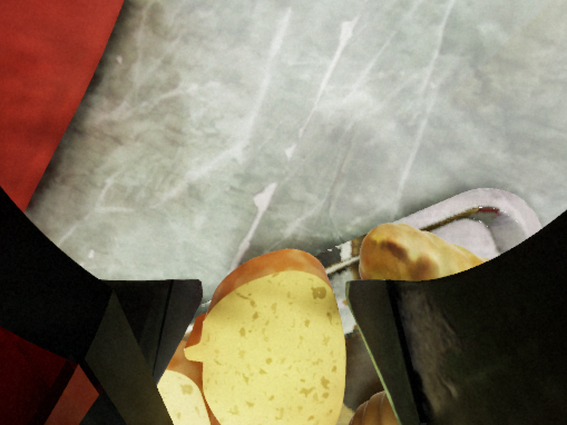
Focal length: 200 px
camera proximity the spot at (446,150) vs the bread slice @ (261,307): bread slice @ (261,307)
depth reading for the spot at (12,26) (inches): 3.6
the spot at (203,48) depth (inches): 5.2
